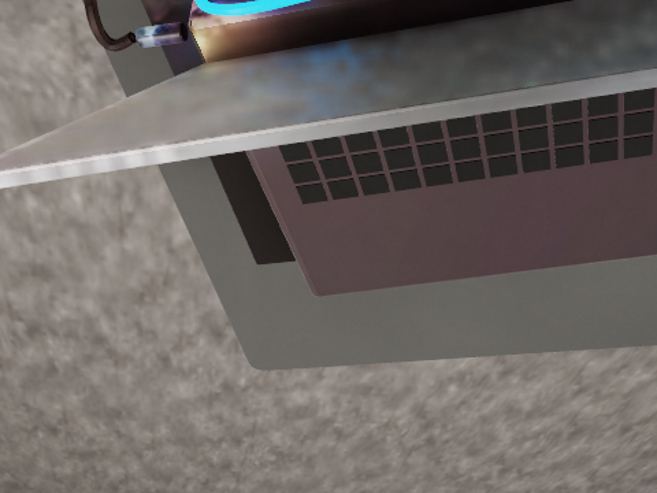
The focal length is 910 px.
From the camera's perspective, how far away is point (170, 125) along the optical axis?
0.871 ft

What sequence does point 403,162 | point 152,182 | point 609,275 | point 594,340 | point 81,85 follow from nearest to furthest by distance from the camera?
point 403,162 < point 609,275 < point 594,340 < point 81,85 < point 152,182

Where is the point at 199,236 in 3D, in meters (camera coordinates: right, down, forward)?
(-0.113, -0.009, 0.798)

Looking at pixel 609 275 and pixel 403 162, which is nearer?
pixel 403 162

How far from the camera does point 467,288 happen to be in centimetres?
85.0

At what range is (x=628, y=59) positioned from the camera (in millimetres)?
225

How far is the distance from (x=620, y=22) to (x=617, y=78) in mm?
107

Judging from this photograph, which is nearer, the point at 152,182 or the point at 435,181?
the point at 435,181

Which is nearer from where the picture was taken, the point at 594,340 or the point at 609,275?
the point at 609,275

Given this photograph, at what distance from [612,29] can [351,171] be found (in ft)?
0.826

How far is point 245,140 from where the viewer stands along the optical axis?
0.229 metres

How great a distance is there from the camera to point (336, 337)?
925 millimetres

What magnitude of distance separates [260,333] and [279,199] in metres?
0.393

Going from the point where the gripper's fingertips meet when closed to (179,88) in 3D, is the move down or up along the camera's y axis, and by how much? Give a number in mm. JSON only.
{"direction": "up", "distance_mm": 75}

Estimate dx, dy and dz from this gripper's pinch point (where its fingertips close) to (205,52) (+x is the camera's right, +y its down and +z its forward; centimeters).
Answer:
(-5.9, -11.0, 36.3)

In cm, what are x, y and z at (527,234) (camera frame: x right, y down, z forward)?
(12.6, -0.7, 57.0)

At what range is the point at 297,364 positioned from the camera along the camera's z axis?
0.971m

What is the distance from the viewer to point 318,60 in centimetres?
37.1

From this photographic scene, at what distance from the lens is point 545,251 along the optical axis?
583 mm

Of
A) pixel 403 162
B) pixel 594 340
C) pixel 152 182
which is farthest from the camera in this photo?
pixel 152 182

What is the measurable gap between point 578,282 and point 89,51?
1157mm

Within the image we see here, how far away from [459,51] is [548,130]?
0.201m

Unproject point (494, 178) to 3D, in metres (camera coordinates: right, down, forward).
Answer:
(0.098, -0.040, 0.529)

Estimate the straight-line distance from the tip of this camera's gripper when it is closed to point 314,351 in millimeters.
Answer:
855

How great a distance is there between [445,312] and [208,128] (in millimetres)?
663

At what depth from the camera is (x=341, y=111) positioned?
23.0 cm

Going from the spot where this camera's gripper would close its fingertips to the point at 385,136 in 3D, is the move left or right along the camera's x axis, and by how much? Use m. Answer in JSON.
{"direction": "right", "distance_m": 0.034}
